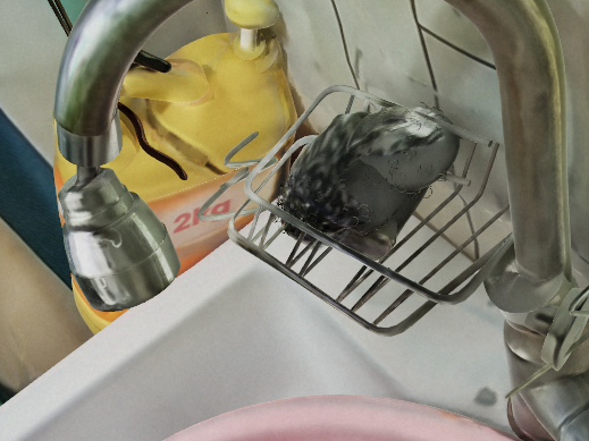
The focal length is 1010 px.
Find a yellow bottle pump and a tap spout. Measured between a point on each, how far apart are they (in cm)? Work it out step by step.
Yellow bottle pump: pixel (245, 8), depth ≈ 58.8 cm
Tap spout: pixel (94, 200), depth ≈ 38.2 cm
Offset across the image ≈ 14.9 cm
Depth offset = 58.8 - 38.2 = 20.6 cm
Straight-line distance = √(offset across the image² + depth offset²) = √(14.9² + 20.6²) = 25.4 cm
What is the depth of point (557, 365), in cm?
43.3
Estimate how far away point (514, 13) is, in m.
0.325
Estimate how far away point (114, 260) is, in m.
0.388
